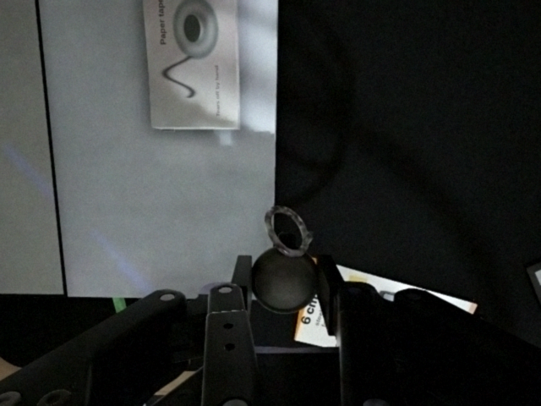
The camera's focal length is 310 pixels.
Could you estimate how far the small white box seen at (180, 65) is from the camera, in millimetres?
~169 millimeters
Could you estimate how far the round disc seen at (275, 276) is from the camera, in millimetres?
~147 millimeters
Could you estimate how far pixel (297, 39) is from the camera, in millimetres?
~197 millimeters
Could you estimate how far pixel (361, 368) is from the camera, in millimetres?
~66 millimeters
